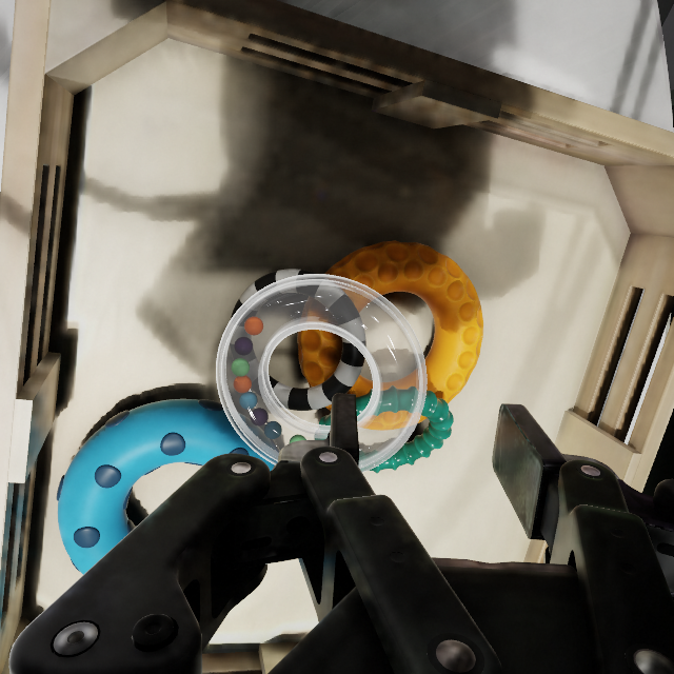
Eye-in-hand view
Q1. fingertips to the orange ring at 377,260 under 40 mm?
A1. no

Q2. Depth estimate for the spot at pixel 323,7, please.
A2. approx. 223 mm

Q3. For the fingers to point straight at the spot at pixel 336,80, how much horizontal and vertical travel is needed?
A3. left: 27 mm, up: 107 mm

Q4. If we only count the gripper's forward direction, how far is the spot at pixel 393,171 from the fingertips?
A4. approx. 101 mm

